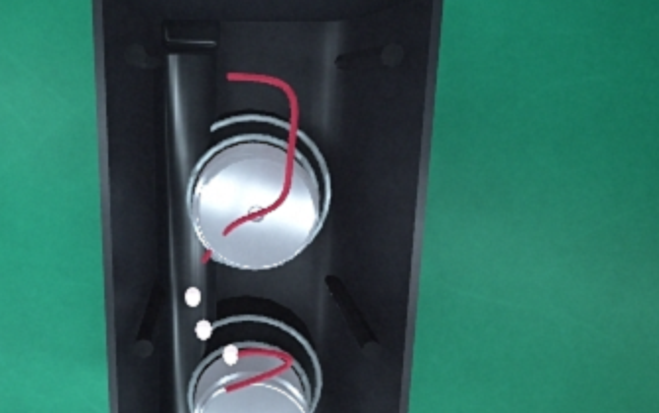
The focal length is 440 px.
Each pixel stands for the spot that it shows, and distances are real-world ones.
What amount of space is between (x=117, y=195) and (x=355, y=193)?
9.1cm

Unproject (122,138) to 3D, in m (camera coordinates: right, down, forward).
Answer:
(-0.065, -0.021, 0.122)

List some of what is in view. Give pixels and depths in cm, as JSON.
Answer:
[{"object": "housing", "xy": [294, 386], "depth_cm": 17.0}]

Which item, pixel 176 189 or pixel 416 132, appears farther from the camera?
pixel 176 189

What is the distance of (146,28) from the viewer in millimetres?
142

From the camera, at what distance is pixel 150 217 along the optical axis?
0.532 ft

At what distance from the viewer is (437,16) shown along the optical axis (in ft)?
0.400

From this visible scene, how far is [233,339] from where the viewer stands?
17.8 cm

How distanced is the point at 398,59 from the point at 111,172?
0.087 m

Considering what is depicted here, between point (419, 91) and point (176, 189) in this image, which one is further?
point (176, 189)

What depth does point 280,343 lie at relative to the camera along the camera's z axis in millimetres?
184

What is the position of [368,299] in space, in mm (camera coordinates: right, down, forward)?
(9, 31, 171)

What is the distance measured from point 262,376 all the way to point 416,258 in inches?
2.65

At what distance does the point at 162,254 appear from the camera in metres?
0.163

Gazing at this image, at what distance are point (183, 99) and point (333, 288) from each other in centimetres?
9.6

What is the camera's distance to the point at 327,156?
0.183 m

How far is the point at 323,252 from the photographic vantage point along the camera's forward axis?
0.639ft
